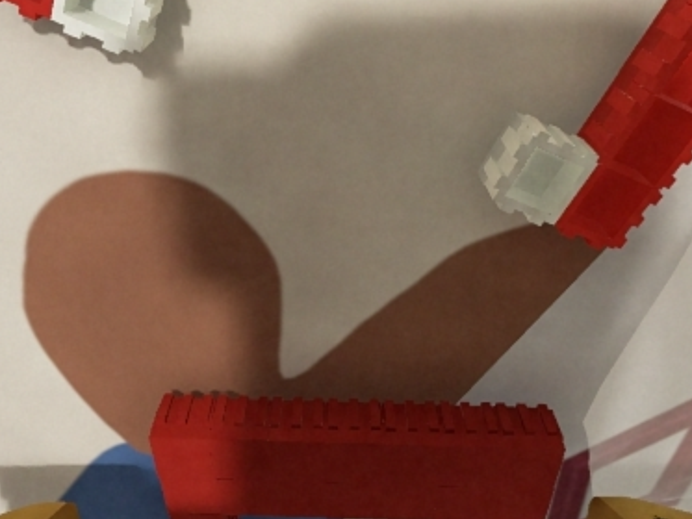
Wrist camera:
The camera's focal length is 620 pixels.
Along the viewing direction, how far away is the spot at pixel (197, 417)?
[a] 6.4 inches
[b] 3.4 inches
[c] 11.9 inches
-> b
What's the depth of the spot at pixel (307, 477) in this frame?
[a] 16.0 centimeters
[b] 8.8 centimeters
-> b
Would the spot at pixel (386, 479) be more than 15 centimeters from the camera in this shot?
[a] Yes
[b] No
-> b
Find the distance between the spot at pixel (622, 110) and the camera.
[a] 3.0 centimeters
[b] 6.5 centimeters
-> b
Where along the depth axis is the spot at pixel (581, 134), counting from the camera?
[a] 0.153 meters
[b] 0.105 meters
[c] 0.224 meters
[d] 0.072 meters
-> d
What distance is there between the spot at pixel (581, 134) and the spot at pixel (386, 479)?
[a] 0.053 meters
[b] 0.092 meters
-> a
